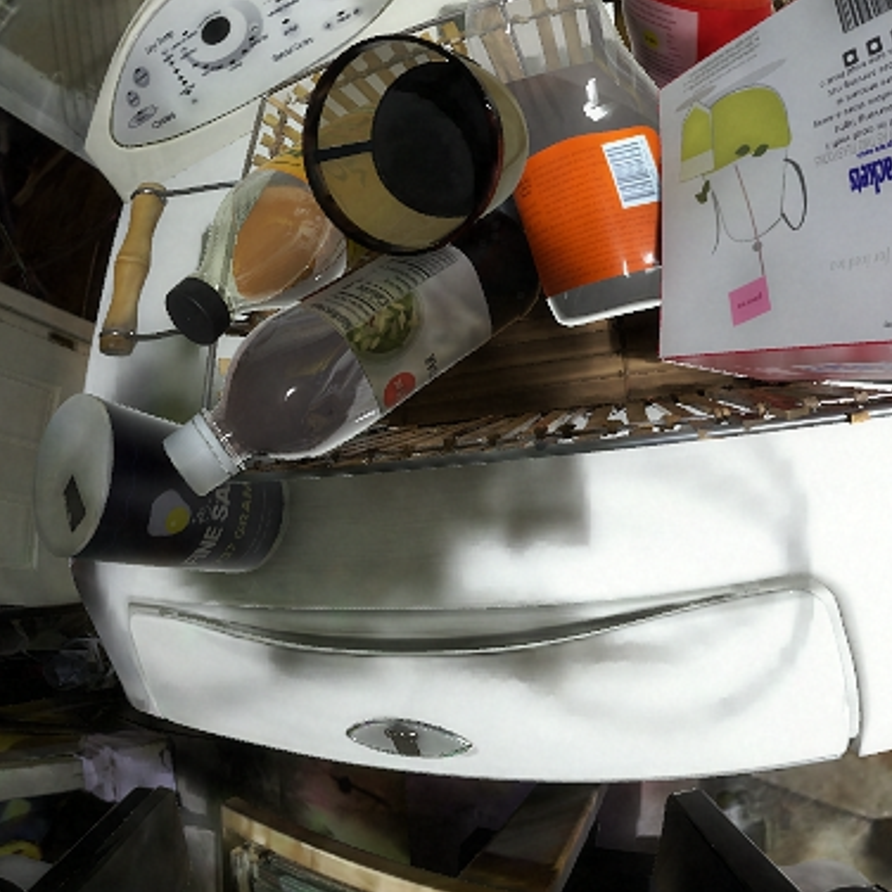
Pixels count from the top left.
The left-right offset of the round strainer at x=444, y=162 with respect to the end effector is 0.9cm to the right.
In the left-right direction, the plastic bottle at x=345, y=387 is displaced from the claw by 3.2cm to the left.
To be level with the white appliance panel at x=774, y=667, the gripper must still advance 15.1cm.
With the gripper as reference, point x=577, y=743 sits to the right.
